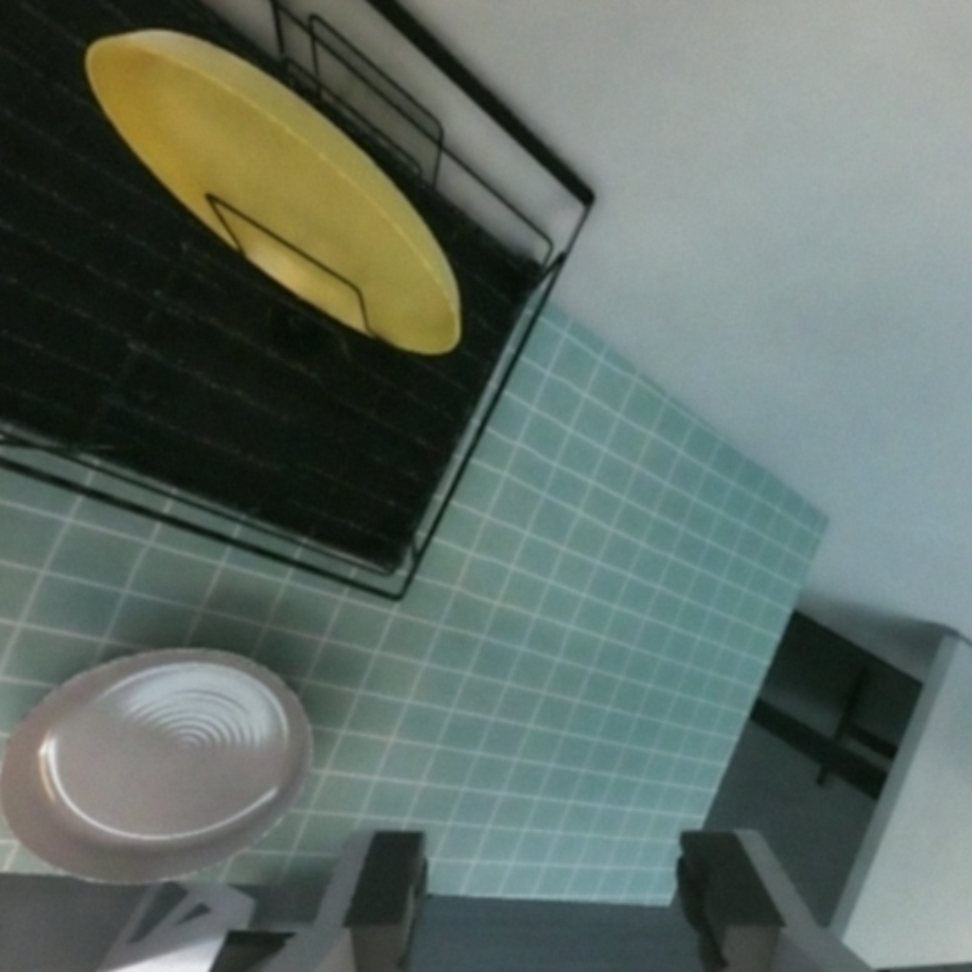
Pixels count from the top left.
How far ahead along the tool axis is the black dish rack at (334,443) from the TCP? 269 mm
Find the left/right offset of the light grey plate at (122,756) relative to the tips of the gripper. 302 mm to the left
By how much should the gripper move forward to bring its tips level with the light grey plate at (122,756)? 180 mm
